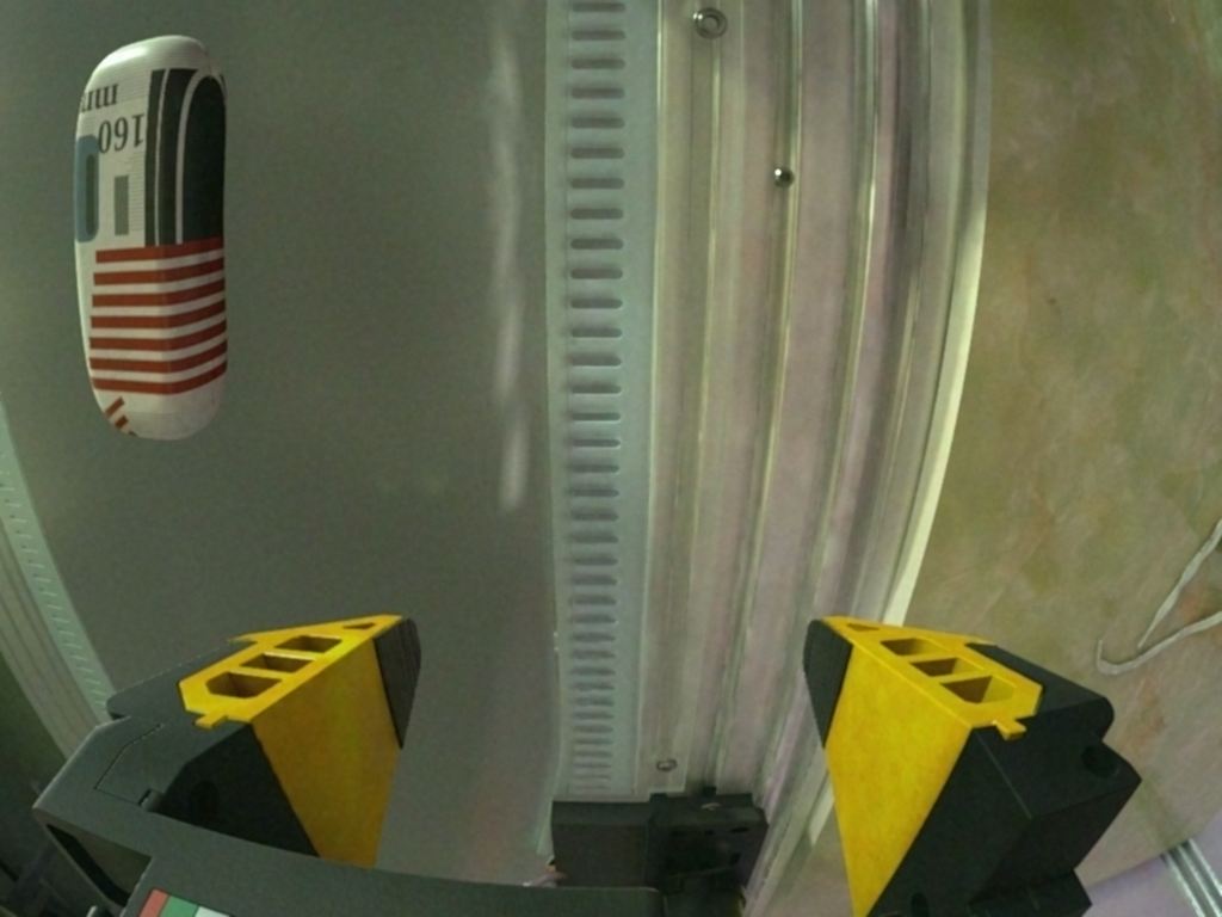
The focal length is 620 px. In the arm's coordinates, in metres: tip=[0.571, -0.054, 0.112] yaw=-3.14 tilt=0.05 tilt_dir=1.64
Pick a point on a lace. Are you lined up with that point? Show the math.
Lace: pixel (1143, 658)
Going straight down, the gripper lands at: (609, 437)
Gap right in the image ≈ 0.367 m
Gap up in the image ≈ -0.158 m
Image right, in the arm's axes = (cos(yaw), sin(yaw)) = (cos(-3.14), sin(-3.14)) = (-1.000, -0.002)
Image up, in the arm's axes = (-sin(yaw), cos(yaw)) = (0.002, -1.000)
Move = gap right × image right + gap up × image up = 0.367 × (-1.000, -0.002) + (-0.158) × (0.002, -1.000) = (-0.367, 0.157) m
Goal = tip + move = (0.571, -0.054) + (-0.367, 0.157) = (0.204, 0.103) m
Distance to move = √((-0.367)² + 0.157²) = 0.399 m
Lined up (within 0.02 m)? 0.399 ≥ 0.02, so no
